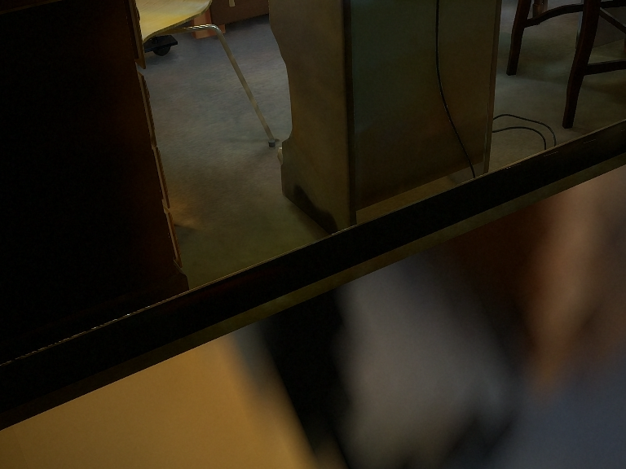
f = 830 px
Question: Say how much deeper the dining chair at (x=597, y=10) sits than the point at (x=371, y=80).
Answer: Around 0.49m, I think.

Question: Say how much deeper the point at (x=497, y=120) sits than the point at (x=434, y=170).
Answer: Around 0.51m, I think.

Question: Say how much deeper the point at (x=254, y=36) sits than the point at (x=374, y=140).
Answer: Around 1.34m, I think.

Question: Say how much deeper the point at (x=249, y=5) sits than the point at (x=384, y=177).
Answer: Around 1.24m, I think.

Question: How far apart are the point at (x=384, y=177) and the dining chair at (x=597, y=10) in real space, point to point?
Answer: About 0.85m.

